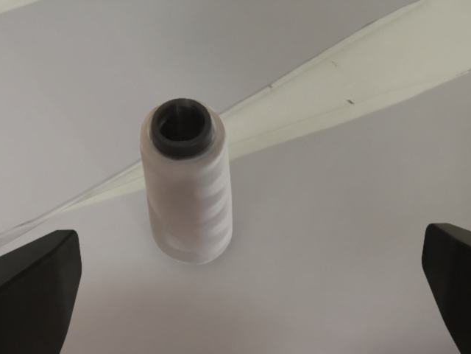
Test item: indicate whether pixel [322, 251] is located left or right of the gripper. right
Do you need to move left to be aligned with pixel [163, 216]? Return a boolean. true
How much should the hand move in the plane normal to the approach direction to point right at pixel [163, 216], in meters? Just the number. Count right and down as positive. [-0.04, 0.07]
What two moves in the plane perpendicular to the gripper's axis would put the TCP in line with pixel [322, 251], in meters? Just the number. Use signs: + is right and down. [0.06, 0.11]
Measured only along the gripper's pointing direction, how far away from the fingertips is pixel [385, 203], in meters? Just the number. 0.23
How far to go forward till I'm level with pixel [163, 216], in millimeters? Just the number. 170
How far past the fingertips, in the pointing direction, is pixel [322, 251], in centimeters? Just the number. 20
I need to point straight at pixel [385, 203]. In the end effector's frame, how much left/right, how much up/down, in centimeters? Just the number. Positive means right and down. [11, 9]
